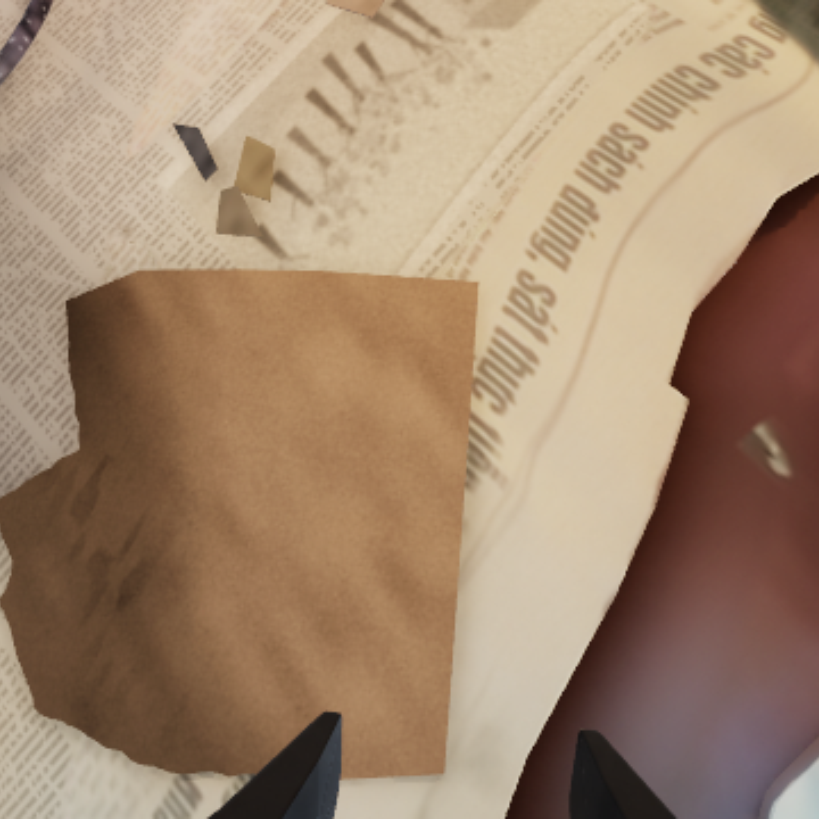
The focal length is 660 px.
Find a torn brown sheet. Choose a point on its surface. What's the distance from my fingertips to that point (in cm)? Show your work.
Where the fingertips would meet: pixel (454, 754), depth ≈ 10.4 cm
Torn brown sheet: pixel (305, 585), depth ≈ 20.6 cm
Ahead = object depth - fingertip depth = 20.6 - 10.4 = 10.2 cm
Right of the fingertips ≈ -3.9 cm
Down from the fingertips ≈ 0.1 cm
Total distance = sqrt(ahead^2 + right^2 + down^2) = sqrt(10.2^2 + (-3.9)^2 + 0.1^2) = 10.9 cm
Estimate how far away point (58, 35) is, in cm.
28.4
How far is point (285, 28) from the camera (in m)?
0.256
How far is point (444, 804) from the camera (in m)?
0.190
